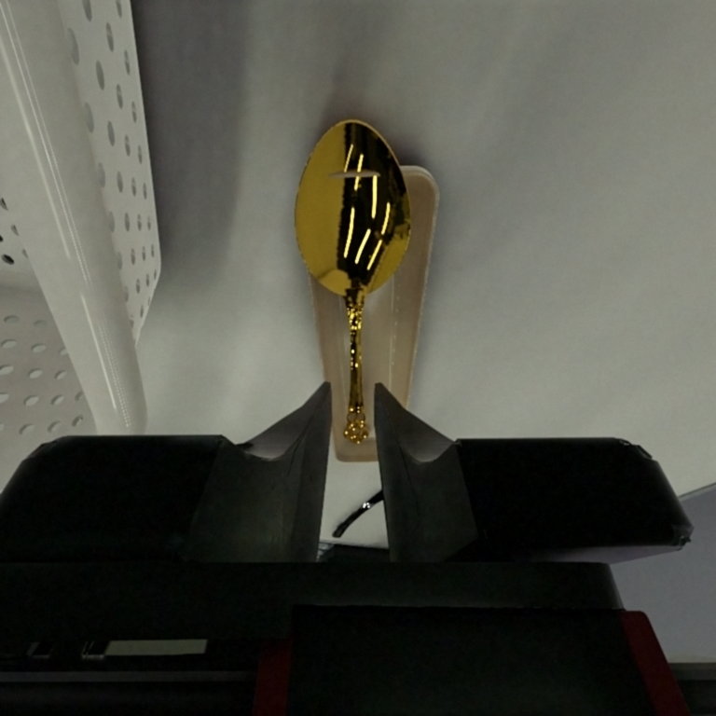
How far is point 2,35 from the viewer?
1.30 inches

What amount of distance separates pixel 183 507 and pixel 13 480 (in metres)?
0.018

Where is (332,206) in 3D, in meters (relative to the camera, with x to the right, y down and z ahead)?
(-0.009, -0.055, 0.118)

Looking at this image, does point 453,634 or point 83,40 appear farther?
point 83,40

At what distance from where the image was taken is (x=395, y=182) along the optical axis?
0.355 ft

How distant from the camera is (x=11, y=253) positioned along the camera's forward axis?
13.8 centimetres

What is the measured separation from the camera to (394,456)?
0.089 m

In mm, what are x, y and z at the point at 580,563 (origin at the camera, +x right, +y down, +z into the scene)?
(18, 17, 27)

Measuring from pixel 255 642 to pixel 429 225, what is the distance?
133 millimetres

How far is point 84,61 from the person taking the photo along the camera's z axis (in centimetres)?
6.2

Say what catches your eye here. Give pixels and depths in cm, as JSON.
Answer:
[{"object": "gold utensil", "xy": [349, 248], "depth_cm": 13.2}]

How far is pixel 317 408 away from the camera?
0.351 ft

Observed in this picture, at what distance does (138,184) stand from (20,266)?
0.092 metres

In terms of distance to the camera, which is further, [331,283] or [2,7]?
[331,283]

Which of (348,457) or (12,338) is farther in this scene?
(348,457)

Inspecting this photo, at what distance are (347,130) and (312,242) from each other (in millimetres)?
39

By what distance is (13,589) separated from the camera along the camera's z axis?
26 millimetres

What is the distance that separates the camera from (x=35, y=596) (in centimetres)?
2.5
